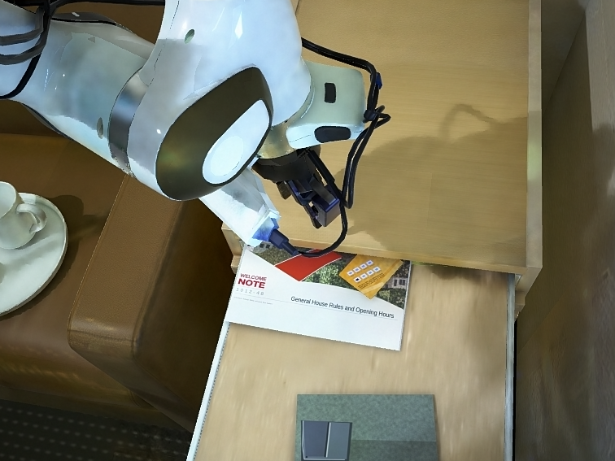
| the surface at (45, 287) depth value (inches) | 40.3 |
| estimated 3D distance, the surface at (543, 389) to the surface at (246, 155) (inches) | 31.5 |
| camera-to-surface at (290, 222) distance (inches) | 29.3 |
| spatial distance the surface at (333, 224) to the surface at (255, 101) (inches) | 13.7 |
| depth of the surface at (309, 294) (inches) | 28.7 |
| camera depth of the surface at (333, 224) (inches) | 29.0 |
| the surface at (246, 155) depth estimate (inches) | 17.1 |
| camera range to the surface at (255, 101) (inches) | 16.0 |
